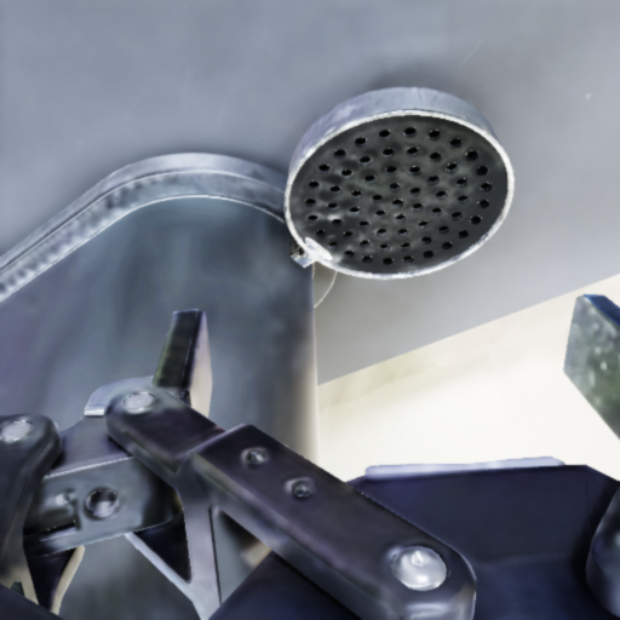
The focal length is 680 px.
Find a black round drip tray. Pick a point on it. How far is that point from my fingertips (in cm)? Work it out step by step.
Where the fingertips would meet: at (381, 316), depth ~ 17.2 cm
Black round drip tray: at (377, 185), depth ~ 26.1 cm
Ahead = object depth - fingertip depth = 26.1 - 17.2 = 8.9 cm
Right of the fingertips ~ 0.8 cm
Down from the fingertips ~ -4.9 cm
Straight-line distance = sqrt(ahead**2 + right**2 + down**2) = sqrt(8.9**2 + 0.8**2 + (-4.9)**2) = 10.2 cm
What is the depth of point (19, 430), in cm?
10.5
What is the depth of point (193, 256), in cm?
27.1
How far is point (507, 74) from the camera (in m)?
0.263
